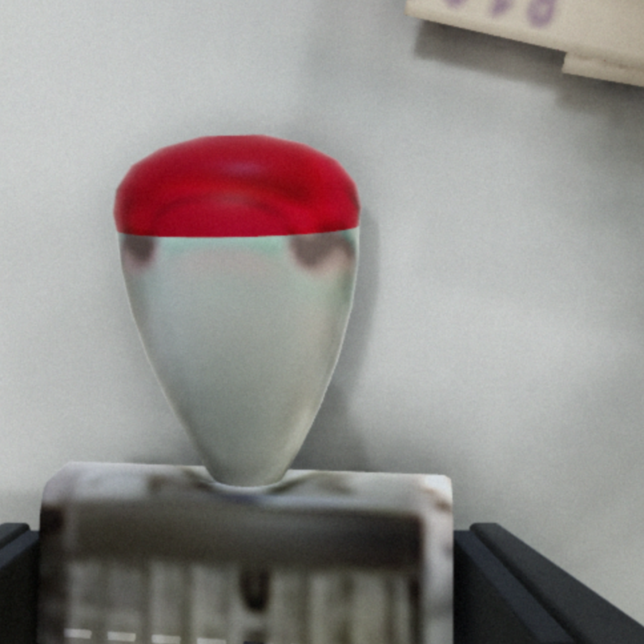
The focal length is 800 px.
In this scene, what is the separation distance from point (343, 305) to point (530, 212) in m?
0.03

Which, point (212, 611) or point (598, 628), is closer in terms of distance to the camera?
point (598, 628)

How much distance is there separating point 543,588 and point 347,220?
4.2cm

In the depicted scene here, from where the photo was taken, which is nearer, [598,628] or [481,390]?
[598,628]

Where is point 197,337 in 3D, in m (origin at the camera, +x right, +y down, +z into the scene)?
(-0.014, 0.002, 0.087)

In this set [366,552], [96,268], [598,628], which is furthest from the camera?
[96,268]

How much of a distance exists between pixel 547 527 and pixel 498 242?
42 mm

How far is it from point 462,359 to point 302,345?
0.102 ft

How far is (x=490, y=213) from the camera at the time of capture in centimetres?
10.4

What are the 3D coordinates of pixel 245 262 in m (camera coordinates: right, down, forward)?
(-0.008, -0.006, 0.084)

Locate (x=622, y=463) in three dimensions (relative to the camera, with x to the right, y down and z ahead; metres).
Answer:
(0.041, 0.019, 0.112)

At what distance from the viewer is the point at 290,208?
0.08 metres

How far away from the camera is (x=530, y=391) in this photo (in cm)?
11.1

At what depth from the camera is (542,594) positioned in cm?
7.6

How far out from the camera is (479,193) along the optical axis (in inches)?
4.08

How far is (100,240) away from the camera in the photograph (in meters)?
0.11

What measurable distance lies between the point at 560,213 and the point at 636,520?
45 millimetres

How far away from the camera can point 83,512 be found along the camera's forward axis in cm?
9.7

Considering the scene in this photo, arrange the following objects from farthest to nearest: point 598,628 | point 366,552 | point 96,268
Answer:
point 96,268
point 366,552
point 598,628

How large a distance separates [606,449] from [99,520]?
6.8cm

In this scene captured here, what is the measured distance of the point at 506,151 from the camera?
0.10 meters

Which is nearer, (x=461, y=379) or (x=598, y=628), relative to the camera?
(x=598, y=628)

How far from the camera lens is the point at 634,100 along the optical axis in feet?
0.32
